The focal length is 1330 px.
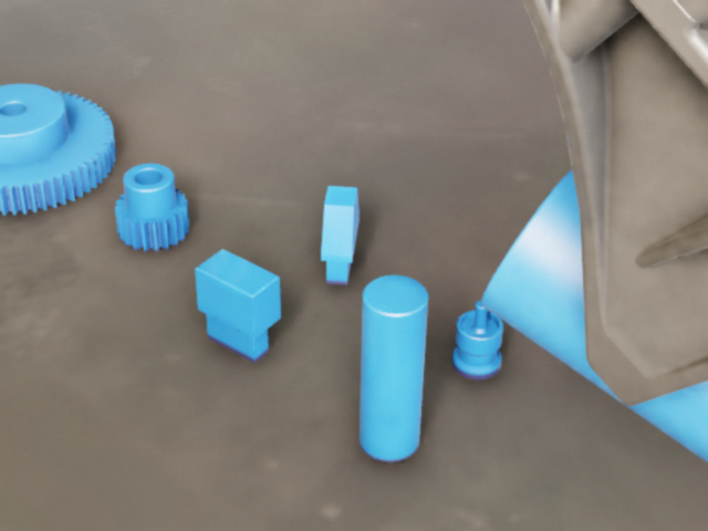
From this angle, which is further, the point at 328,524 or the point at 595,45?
the point at 328,524

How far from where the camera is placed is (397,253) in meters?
0.409

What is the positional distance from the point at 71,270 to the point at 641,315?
0.219 metres

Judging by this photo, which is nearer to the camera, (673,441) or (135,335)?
(673,441)

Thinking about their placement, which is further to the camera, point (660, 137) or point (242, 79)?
point (242, 79)

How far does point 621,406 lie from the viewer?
1.168 feet

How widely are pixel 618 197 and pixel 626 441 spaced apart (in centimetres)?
14.6

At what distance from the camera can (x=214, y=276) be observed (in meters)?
0.357

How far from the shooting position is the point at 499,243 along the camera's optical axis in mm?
413

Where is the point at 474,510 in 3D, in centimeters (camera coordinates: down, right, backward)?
(6.0, 3.0, -32.6)

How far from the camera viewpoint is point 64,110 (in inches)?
17.08

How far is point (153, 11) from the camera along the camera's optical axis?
53.4 cm

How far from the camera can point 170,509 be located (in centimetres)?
32.5

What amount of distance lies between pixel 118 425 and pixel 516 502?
0.105m

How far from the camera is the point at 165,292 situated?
0.392 metres

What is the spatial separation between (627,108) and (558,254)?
4.7cm

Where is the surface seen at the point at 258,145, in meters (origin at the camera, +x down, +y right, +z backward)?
(-0.041, -0.033, -0.456)
